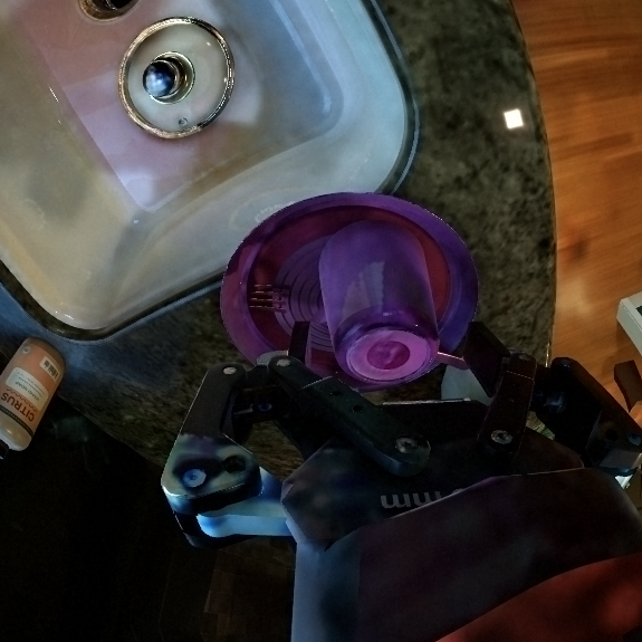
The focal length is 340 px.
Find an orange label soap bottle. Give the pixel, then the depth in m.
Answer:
(17, 399), 0.241 m

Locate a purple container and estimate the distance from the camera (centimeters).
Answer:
(391,307), 16.1 centimeters

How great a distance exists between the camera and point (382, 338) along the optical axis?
167 mm

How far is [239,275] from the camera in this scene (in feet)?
0.768

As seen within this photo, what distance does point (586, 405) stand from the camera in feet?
0.304

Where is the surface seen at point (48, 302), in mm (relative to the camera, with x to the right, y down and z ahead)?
(-308, -20, 299)

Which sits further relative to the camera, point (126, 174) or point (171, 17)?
point (126, 174)

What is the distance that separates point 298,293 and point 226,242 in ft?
0.273

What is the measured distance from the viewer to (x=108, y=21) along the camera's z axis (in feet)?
0.818

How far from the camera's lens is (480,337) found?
0.479ft

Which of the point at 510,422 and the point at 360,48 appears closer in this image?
the point at 510,422

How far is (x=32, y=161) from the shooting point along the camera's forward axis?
0.927 feet

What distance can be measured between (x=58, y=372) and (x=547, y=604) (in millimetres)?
431

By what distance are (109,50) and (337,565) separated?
0.522 metres

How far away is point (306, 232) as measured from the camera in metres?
0.216

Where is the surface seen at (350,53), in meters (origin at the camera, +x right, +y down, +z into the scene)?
(0.020, -0.183, 0.182)

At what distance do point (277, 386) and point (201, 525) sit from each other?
2.17 inches

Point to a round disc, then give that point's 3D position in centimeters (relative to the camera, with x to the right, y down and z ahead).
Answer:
(164,86), at (-16.7, -24.9, 27.7)

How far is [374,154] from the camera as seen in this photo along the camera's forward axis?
0.220 meters

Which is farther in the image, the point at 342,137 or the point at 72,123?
the point at 72,123
